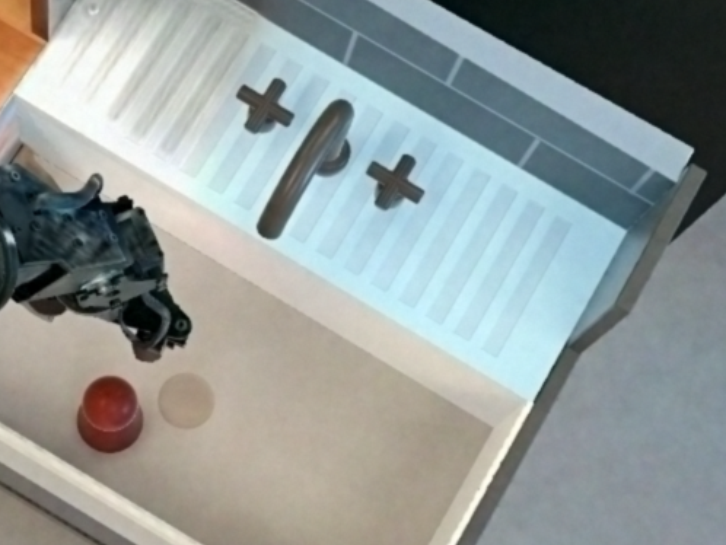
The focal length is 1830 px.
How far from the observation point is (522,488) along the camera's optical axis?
155.7cm

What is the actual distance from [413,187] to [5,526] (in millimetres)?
630

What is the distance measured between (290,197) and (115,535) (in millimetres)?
474

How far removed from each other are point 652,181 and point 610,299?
2.71 inches

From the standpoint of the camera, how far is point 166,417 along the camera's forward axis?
3.546 feet

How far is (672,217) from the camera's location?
0.949 metres

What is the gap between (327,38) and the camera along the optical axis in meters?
1.032

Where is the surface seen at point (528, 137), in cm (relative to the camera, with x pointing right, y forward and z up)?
(9.1, 100.8, 7.4)

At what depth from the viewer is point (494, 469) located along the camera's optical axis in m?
1.006

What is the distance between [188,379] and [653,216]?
11.61 inches

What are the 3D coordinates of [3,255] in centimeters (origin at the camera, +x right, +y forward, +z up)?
(-14.6, 74.1, 0.7)

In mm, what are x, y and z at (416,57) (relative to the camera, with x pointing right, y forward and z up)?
(29, 992, 117)

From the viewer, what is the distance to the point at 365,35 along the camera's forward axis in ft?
3.287

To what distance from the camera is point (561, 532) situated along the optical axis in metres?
1.552

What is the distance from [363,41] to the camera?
1.010 meters

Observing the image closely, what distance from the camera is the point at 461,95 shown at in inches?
39.58
